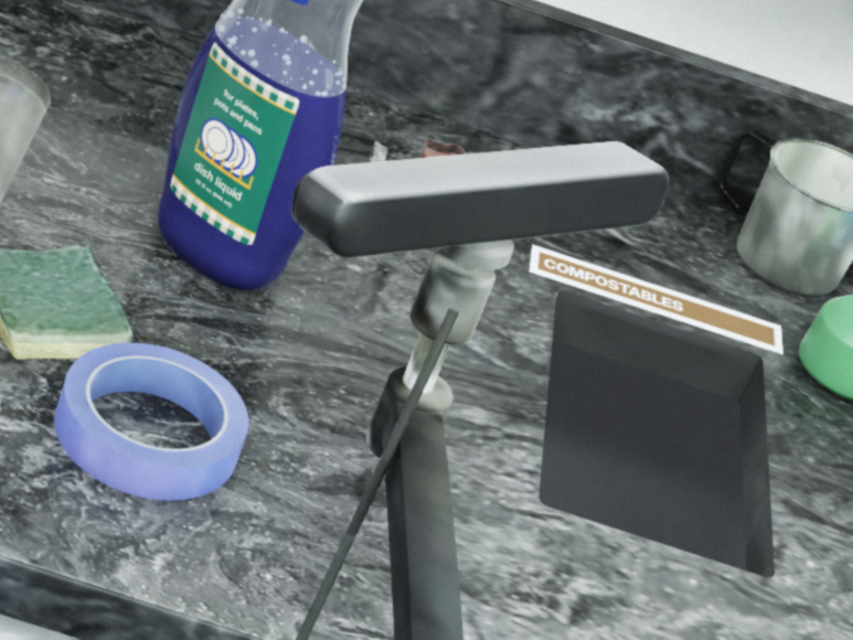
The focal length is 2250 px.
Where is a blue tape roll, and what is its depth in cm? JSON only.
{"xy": [223, 417], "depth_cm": 125.5}
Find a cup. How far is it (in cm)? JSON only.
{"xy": [813, 182], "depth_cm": 162.8}
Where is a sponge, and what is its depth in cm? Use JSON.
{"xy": [34, 287], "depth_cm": 131.7}
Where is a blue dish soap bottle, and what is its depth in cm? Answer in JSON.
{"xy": [283, 20], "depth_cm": 129.4}
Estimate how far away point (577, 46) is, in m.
1.607
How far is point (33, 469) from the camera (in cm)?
121.1
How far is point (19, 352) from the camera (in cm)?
128.3
